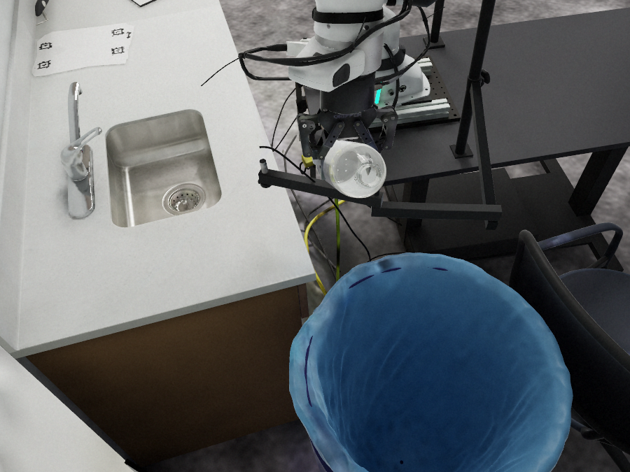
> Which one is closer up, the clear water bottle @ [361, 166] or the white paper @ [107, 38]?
The clear water bottle
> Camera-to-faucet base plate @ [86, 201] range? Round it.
1.3 m
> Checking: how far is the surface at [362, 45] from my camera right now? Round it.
0.7 m
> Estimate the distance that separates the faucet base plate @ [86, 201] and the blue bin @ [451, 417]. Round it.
1.1 m
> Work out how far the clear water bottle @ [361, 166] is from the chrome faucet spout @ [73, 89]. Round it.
1.0 m
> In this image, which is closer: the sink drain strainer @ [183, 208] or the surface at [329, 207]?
The sink drain strainer @ [183, 208]
